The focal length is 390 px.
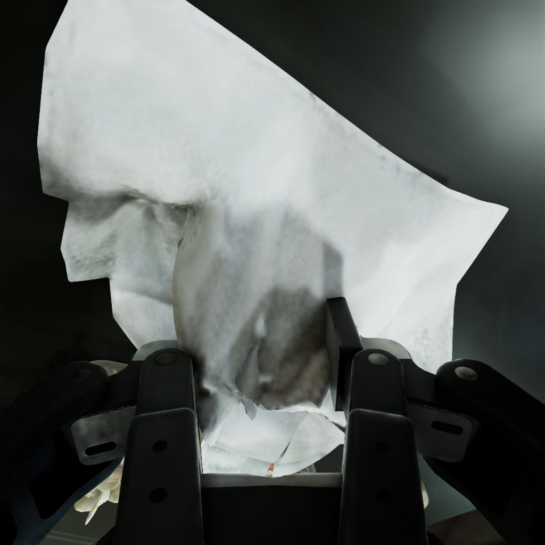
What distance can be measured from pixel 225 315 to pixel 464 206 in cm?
8.6

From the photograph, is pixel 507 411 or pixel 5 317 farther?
pixel 5 317

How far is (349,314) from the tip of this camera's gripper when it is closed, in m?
0.03

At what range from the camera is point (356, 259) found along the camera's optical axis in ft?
0.41

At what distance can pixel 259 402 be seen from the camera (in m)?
0.11

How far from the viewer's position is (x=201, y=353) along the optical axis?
9.7 centimetres

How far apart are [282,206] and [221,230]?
0.02 meters

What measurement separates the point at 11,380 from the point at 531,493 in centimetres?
27.9

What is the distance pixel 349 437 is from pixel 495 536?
42.7 cm

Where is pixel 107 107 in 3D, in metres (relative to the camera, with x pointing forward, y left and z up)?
(0.088, 0.037, 0.037)

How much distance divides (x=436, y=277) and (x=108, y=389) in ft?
0.40

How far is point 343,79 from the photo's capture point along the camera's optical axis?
14.6 cm

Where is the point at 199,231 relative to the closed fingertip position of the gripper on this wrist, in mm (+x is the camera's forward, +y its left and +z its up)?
(-30, 20, 26)

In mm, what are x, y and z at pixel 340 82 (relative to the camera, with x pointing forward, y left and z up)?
(146, -26, 71)

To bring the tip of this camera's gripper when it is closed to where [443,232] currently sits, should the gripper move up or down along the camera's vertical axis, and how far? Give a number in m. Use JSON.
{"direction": "up", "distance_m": 0.028}

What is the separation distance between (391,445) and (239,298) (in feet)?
0.18

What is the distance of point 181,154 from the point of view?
0.10 m

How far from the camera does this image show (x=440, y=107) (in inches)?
5.94

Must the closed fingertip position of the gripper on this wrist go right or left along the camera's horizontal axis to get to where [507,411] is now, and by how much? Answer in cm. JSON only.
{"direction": "right", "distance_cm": 4.7}

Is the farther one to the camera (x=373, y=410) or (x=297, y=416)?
(x=297, y=416)

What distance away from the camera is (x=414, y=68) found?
14.3 centimetres

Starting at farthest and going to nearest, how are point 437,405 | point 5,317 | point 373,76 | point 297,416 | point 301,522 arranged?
point 5,317
point 297,416
point 373,76
point 437,405
point 301,522

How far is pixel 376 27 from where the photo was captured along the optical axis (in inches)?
5.36

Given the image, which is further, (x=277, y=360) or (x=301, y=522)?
(x=277, y=360)

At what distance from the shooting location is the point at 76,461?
3.59 inches

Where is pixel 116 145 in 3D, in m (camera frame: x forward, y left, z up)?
(0.091, 0.036, 0.030)

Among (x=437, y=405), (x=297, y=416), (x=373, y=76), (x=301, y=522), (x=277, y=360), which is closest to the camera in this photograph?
(x=301, y=522)
